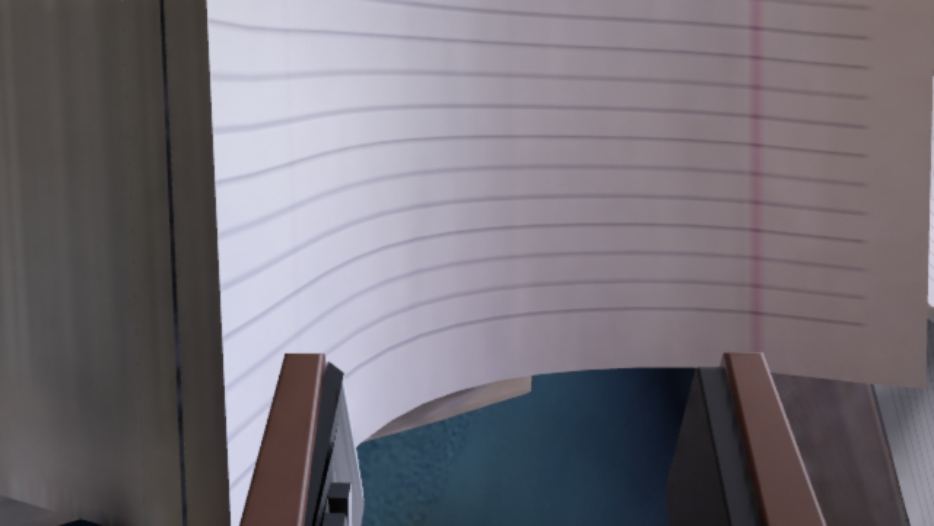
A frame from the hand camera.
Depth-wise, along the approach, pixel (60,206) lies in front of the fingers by 0.065 m.
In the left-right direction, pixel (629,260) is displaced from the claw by 0.039 m to the right.
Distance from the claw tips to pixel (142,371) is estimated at 0.083 m.
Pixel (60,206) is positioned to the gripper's left.
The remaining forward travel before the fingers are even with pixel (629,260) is 0.133 m.
